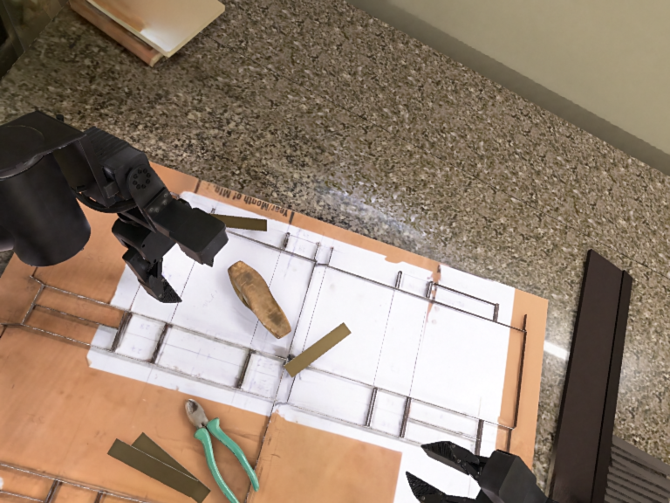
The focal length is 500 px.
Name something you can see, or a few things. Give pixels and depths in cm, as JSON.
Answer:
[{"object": "brown lumpy block", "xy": [248, 279], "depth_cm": 82.7}, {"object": "green handled pliers", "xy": [202, 435], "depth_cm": 74.5}, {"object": "olive brown strip", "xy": [301, 361], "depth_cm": 82.5}]

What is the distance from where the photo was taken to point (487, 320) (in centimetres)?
94.5

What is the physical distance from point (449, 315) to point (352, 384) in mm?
229

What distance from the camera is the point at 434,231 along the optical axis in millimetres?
1001

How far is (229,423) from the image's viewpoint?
0.775 metres

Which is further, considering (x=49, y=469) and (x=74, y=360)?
(x=74, y=360)

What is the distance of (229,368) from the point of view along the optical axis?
0.803 m

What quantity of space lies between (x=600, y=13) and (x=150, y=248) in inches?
41.40

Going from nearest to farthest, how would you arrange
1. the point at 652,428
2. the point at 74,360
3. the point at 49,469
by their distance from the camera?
the point at 49,469
the point at 74,360
the point at 652,428

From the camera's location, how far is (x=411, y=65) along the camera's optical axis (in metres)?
1.132

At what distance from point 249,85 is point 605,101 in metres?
0.887

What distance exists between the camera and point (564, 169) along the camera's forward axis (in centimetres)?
114.0

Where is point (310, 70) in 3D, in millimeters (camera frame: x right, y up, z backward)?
(-53, 383, -1059)

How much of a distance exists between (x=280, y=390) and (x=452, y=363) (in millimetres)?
313

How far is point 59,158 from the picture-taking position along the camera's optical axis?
515mm

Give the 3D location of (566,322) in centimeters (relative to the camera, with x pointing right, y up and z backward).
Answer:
(46.5, -14.3, -100.5)

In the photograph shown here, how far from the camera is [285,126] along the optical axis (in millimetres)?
998

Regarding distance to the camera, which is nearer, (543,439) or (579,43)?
(543,439)
